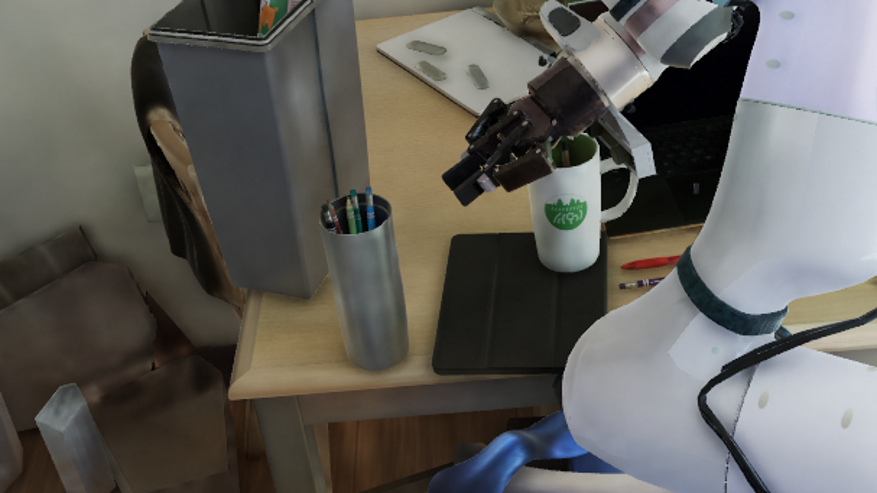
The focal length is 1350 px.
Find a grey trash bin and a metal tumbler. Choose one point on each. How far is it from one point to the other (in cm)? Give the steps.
Grey trash bin: at (307, 122), depth ≈ 153.2 cm
Metal tumbler: at (369, 313), depth ≈ 145.3 cm
Gap across the image ≈ 22.4 cm
Depth gap = 153.2 − 145.3 = 7.9 cm
Total distance = √(gap across the image² + depth gap²) = √(22.4² + 7.9²) = 23.8 cm
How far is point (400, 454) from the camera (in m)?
2.491
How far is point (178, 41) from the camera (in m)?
1.440
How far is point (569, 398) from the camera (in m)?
0.848
